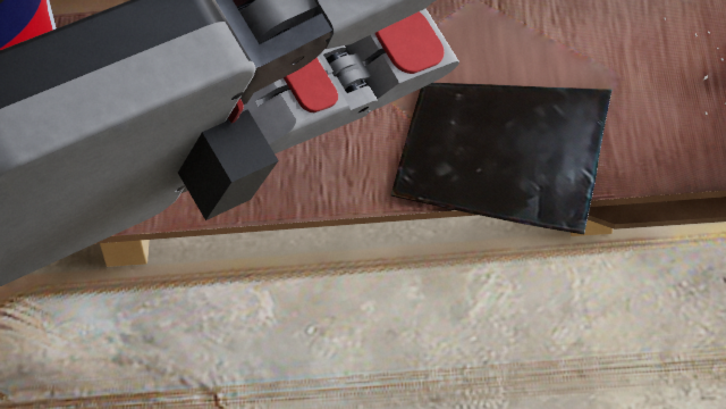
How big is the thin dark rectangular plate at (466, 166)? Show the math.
Real size: about 9.9 cm
Edges: (409, 127), (597, 162)
Size in pixels = sqrt((597 - 409)^2 + (162 - 127)^2) = 191 px
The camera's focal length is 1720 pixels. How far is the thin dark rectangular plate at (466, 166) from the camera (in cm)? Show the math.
Depth = focal length * real size / size in pixels = 1720 * 9.9 / 191 = 89.2 cm
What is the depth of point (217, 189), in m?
0.672
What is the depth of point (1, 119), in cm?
58.0
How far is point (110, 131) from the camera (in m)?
0.599
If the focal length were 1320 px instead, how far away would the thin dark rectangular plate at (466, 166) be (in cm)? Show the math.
Depth = focal length * real size / size in pixels = 1320 * 9.9 / 191 = 68.4 cm
